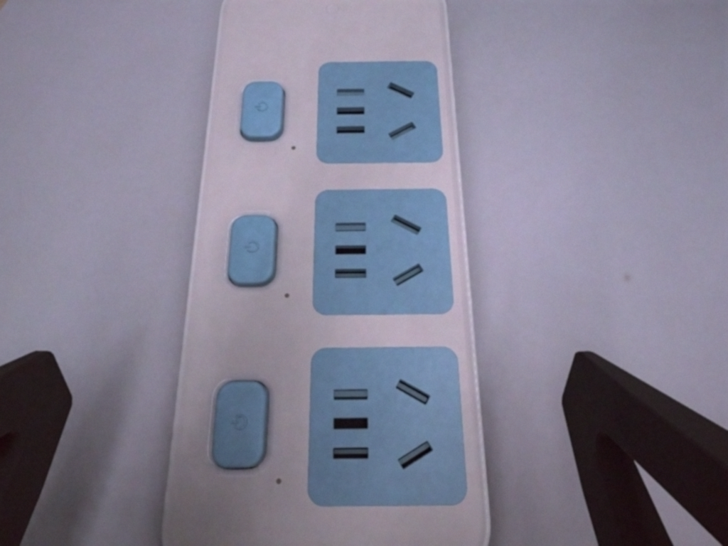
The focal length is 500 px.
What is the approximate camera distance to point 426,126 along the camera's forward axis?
0.454ft

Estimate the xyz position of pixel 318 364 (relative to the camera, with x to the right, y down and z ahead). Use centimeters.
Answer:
(-1.1, 2.1, 11.7)

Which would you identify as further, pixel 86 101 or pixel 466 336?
pixel 86 101

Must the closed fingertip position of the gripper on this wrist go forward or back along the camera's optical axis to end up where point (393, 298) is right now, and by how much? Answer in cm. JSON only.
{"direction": "forward", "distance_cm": 2.3}

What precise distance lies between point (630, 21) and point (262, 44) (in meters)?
0.138

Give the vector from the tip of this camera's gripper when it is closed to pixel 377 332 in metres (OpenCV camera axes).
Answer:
(0.013, -0.006, 0.020)

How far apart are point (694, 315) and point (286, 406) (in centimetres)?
12.2

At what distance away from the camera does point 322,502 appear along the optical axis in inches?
4.20

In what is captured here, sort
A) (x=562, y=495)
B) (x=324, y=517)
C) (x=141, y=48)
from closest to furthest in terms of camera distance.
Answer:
(x=324, y=517), (x=562, y=495), (x=141, y=48)

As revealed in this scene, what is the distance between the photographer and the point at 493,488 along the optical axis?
13.4 centimetres

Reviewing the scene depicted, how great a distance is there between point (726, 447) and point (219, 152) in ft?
0.408

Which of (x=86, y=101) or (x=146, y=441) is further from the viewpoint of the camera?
(x=86, y=101)

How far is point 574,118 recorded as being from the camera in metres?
0.174

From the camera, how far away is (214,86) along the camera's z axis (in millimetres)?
143

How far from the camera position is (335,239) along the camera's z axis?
127 mm

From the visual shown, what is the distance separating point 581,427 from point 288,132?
0.332 feet

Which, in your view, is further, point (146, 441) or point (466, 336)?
point (146, 441)

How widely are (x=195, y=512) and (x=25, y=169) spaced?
0.430 ft

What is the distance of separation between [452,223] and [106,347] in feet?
0.347

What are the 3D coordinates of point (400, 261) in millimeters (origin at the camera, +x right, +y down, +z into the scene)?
(9, -3, 125)

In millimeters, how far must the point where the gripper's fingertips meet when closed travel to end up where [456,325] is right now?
38

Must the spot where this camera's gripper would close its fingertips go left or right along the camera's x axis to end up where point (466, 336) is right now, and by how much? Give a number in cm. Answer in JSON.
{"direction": "right", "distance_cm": 3.4}

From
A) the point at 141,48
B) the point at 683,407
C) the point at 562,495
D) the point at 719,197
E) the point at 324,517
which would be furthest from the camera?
the point at 141,48

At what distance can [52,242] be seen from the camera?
159 millimetres

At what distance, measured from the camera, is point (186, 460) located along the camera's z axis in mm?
110

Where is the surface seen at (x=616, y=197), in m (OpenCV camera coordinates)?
(0.082, -0.024, 0.163)

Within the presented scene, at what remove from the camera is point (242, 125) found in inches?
5.40
